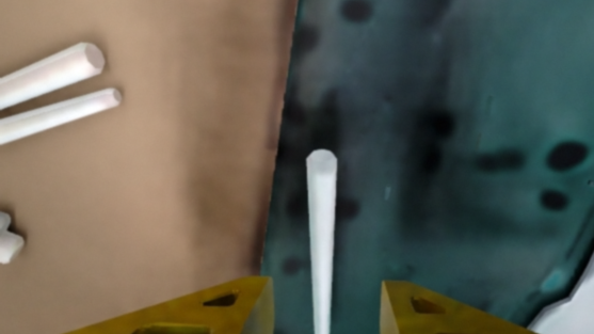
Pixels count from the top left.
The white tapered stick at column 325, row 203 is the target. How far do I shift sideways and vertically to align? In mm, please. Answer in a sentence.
Depth aside, aligning with the white tapered stick at column 325, row 203 needs a move of 0mm right and 16mm up.

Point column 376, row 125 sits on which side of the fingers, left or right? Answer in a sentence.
With the gripper as reference, point column 376, row 125 sits to the right.

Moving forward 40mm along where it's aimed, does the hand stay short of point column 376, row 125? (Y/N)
N

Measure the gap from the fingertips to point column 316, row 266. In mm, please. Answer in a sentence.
The straight-line distance between the gripper tips and point column 316, row 266 is 10mm.

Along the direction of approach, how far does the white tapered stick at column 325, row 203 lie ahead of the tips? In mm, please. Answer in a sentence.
Depth-wise, along the approach, the white tapered stick at column 325, row 203 lies in front of the fingers by 9mm.

